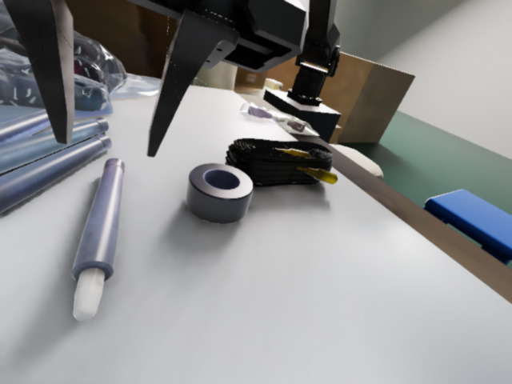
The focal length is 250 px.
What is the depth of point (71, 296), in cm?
11.6
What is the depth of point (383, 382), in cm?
12.0
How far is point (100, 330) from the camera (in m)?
0.107
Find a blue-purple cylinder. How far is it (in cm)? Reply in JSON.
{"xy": [95, 265], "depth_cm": 11.5}
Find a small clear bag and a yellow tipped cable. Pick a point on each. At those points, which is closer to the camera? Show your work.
Small clear bag: pixel (270, 118), depth ≈ 39.8 cm
Yellow tipped cable: pixel (254, 156), depth ≈ 21.6 cm
Depths: 21.6 < 39.8
Closer: yellow tipped cable
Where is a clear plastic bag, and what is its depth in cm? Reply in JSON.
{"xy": [147, 85], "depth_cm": 37.9}
